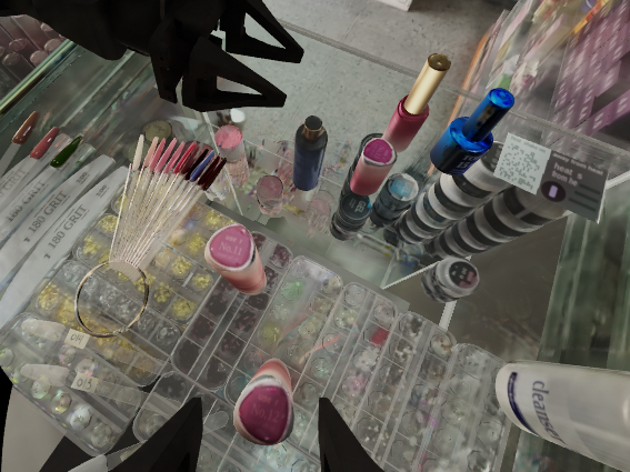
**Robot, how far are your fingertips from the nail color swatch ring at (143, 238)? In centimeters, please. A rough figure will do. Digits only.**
18

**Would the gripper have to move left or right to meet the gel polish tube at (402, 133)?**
right

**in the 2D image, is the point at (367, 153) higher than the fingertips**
yes

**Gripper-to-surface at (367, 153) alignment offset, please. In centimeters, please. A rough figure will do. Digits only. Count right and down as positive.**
+7, -8

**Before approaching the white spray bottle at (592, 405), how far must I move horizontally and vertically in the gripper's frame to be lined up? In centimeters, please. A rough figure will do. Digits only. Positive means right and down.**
+15, +3

